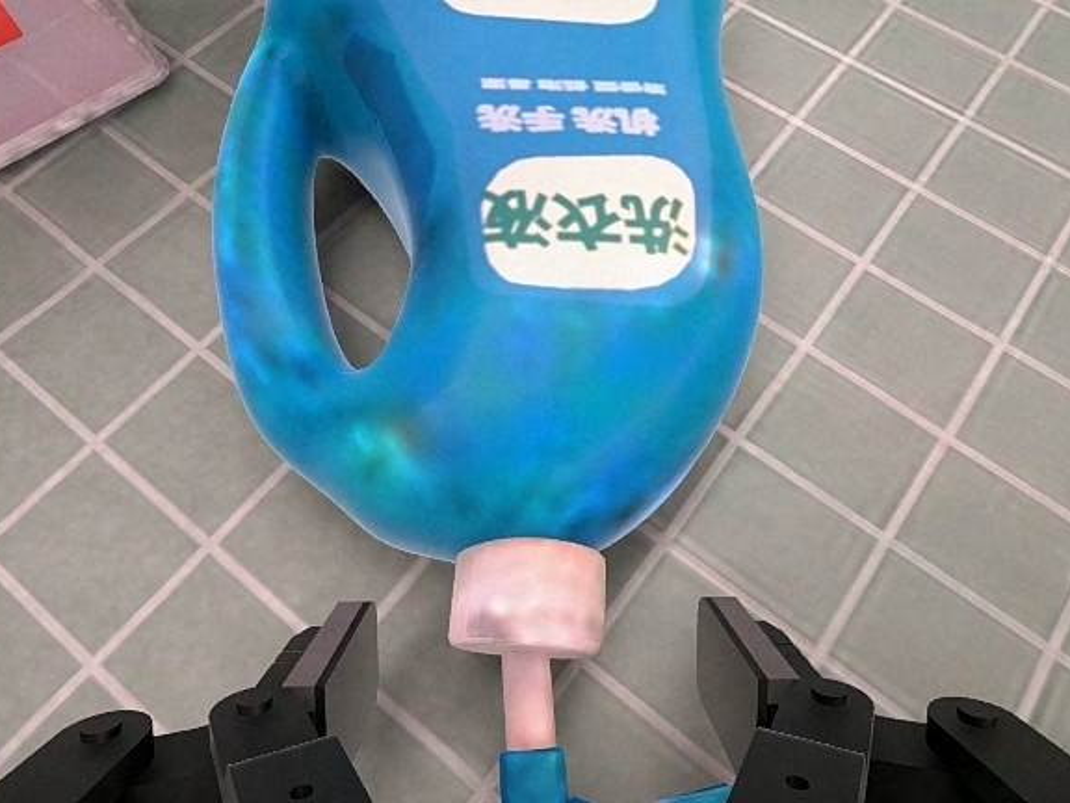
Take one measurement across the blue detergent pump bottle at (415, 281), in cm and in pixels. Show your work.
True span ≈ 12.0 cm
Edge pixels: (215, 281), (763, 281)
Apparent span = 763 − 215 = 548 px
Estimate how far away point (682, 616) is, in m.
0.19
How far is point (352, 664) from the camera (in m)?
0.13
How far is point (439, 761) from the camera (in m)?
0.17
